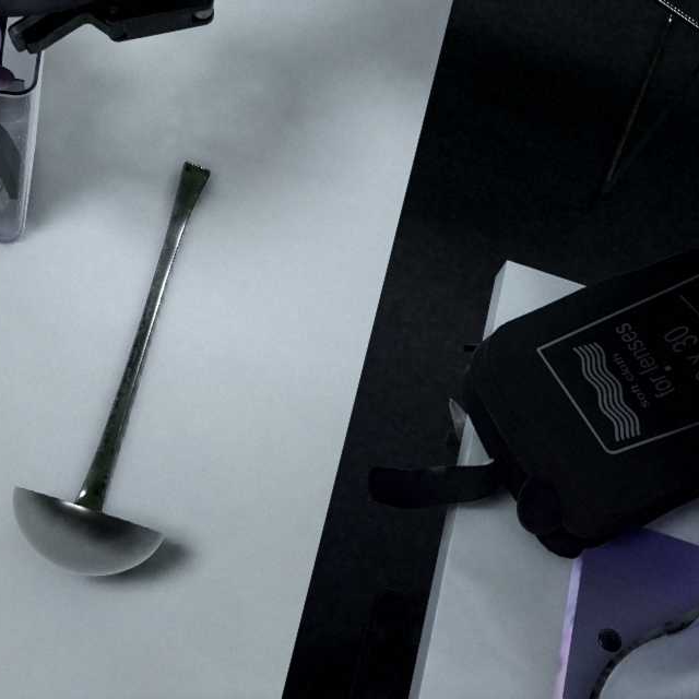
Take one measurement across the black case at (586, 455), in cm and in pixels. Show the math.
True size ≈ 14.0 cm
Endpoints: (521, 315), (622, 532)
Size in pixels = √((622 - 521)² + (532 - 315)²) = 239 px
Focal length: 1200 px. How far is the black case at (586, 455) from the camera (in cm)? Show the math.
Depth = focal length × true size / size in pixels = 1200 × 14.0 / 239 = 70.3 cm
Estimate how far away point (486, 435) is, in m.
0.752
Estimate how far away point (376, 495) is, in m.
0.802
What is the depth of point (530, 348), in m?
0.719
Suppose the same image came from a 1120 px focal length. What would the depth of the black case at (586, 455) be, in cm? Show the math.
Depth = focal length × true size / size in pixels = 1120 × 14.0 / 239 = 65.6 cm
